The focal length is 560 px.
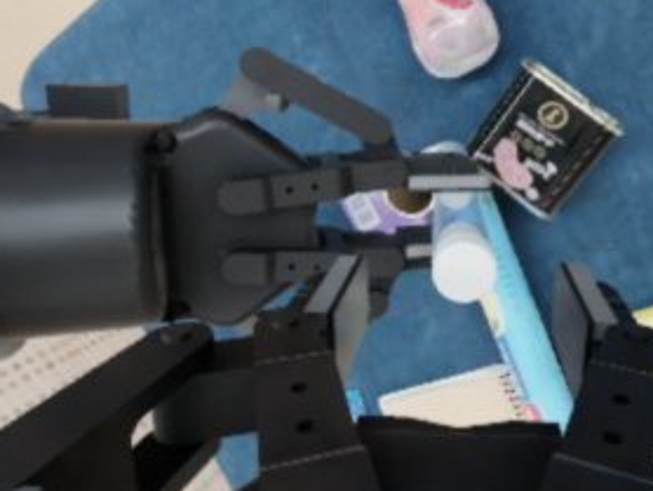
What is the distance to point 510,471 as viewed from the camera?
73 mm

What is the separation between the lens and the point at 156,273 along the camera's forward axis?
20.1cm

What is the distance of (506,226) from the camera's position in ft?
1.610

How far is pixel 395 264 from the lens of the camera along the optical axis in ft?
0.751

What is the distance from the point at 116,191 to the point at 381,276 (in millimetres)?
99

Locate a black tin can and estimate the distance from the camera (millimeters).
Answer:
[541, 139], 404 millimeters

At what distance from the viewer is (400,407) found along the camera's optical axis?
0.604 m

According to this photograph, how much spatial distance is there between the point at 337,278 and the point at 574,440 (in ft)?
0.252

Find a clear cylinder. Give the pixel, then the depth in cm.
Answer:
[461,217], 19.1 cm

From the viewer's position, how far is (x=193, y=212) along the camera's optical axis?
21.6 centimetres

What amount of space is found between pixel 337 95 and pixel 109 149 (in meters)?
0.075

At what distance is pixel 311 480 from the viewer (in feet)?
0.213

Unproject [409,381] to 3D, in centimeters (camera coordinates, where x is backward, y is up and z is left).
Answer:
(-59.9, -14.2, -9.6)

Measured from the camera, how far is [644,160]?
41.0cm

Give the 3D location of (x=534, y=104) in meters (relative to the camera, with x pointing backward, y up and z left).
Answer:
(-0.398, 0.109, -0.162)

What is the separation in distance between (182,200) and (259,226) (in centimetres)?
2.8
